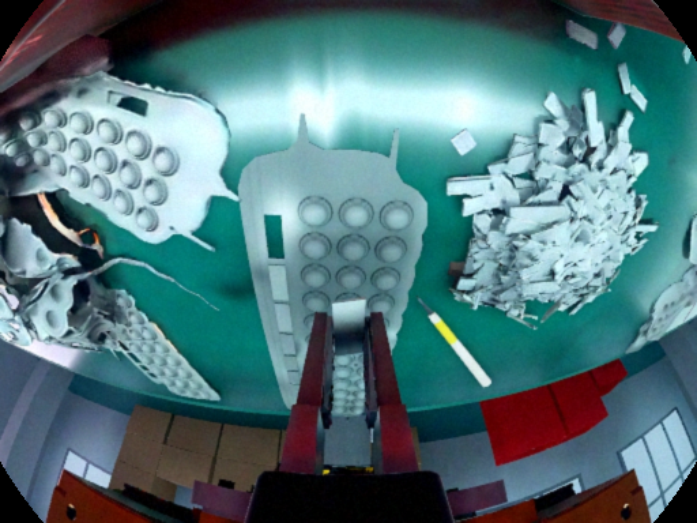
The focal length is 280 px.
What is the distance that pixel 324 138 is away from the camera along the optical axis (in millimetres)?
132

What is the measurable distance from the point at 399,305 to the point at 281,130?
0.14m

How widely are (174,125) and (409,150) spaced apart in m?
0.13

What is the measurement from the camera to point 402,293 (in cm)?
19.2

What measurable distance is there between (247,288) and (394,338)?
0.406 feet

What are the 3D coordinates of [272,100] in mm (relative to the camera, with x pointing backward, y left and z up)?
(-119, 38, 81)

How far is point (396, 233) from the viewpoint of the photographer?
0.535 ft

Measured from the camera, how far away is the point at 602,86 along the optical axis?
0.319ft

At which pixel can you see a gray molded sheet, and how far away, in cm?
(358, 206), 14.9 cm

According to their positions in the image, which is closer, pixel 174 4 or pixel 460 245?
pixel 174 4

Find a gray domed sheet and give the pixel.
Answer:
[165,184]

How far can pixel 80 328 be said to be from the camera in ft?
0.49

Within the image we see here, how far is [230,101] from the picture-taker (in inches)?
4.61

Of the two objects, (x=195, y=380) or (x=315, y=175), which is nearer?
(x=315, y=175)

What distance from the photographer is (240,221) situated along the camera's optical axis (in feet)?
0.52

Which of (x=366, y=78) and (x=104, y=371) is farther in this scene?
(x=104, y=371)

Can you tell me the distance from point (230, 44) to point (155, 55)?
0.155ft

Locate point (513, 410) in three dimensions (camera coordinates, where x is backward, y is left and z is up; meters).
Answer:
(-1.423, -1.098, -0.989)

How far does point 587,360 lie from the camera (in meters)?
0.29
